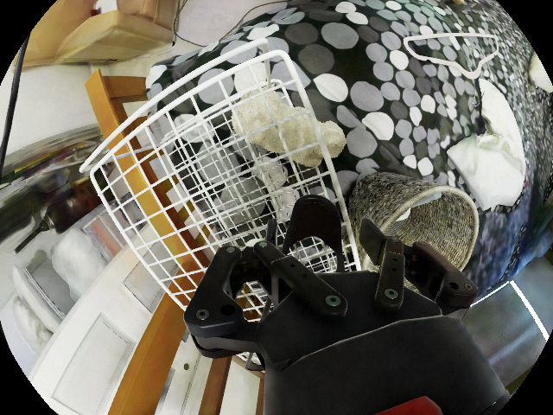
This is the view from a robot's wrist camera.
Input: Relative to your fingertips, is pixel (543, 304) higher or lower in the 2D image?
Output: Pixel (543, 304) is lower in the 2D image.
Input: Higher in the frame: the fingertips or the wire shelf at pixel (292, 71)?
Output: In the frame, the wire shelf at pixel (292, 71) appears higher than the fingertips.
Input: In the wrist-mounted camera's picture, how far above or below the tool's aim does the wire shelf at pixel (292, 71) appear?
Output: Approximately 127 millimeters up.
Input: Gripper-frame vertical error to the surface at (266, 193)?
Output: It's 79 millimeters down in the gripper's frame.
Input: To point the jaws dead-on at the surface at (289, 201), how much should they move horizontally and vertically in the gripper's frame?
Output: Move 3 millimeters left and 106 millimeters down.
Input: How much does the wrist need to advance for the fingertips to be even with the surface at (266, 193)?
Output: Close to 367 millimeters.
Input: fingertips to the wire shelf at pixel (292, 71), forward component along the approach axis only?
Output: Something like 14 millimeters.
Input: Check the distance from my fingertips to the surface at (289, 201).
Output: Around 399 millimeters, I'd say.
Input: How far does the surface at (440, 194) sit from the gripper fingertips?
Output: About 292 millimeters straight-line.
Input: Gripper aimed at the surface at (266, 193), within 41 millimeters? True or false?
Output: False
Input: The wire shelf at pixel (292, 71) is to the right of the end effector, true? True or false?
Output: False
